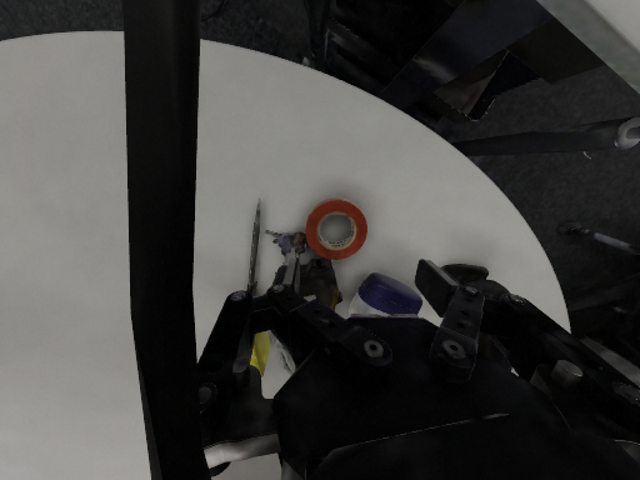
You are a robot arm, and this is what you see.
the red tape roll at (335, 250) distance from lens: 0.23 m
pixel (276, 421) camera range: 0.06 m
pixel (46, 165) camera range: 0.22 m
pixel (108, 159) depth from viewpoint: 0.22 m
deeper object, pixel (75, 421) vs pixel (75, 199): pixel (75, 421)
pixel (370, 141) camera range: 0.22 m
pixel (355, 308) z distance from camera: 0.24 m
